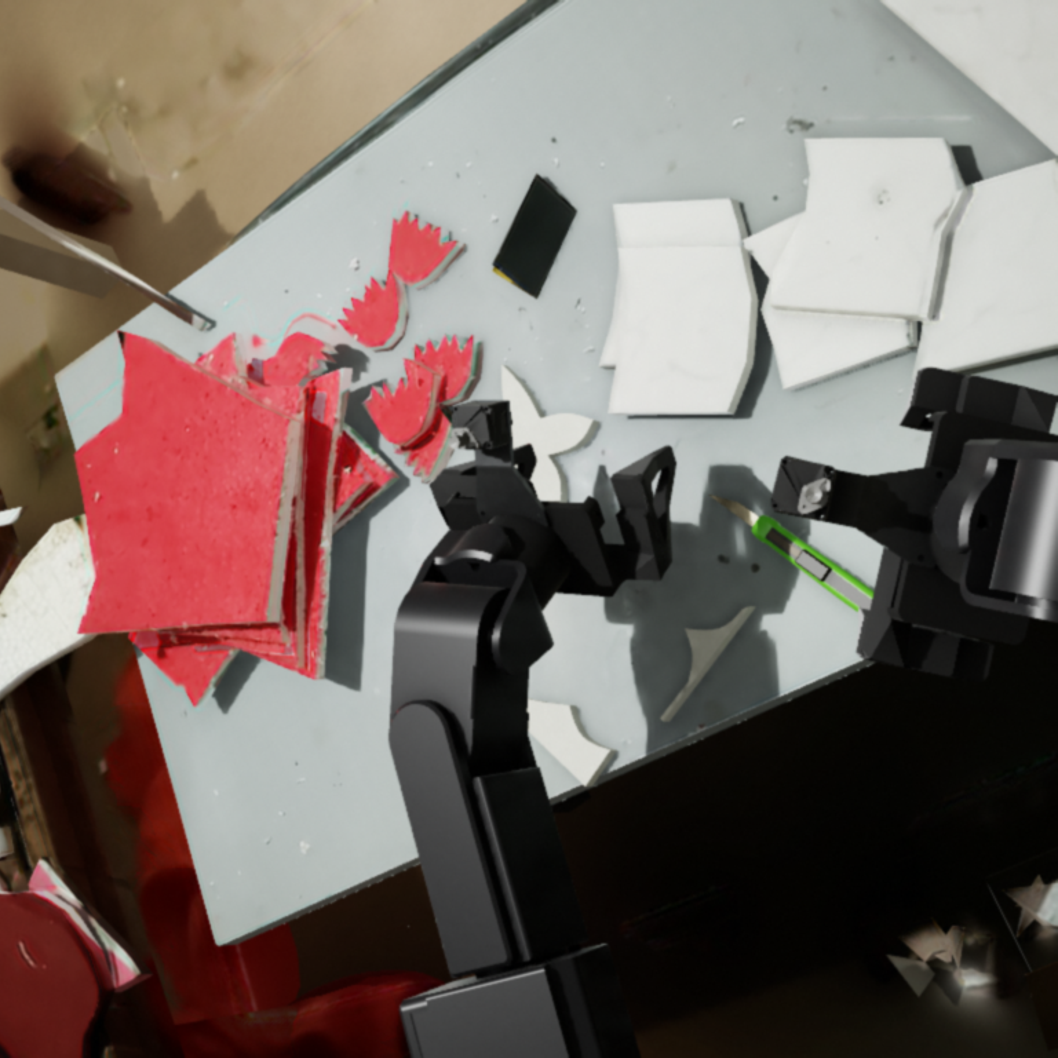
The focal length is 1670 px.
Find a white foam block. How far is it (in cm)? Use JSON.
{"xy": [688, 307], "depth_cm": 108.5}
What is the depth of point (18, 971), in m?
1.28
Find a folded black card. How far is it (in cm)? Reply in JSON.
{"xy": [525, 240], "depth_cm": 118.6}
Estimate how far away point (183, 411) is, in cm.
126.2
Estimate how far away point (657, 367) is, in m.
1.09
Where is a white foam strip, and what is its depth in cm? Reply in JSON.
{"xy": [47, 580], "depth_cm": 136.3}
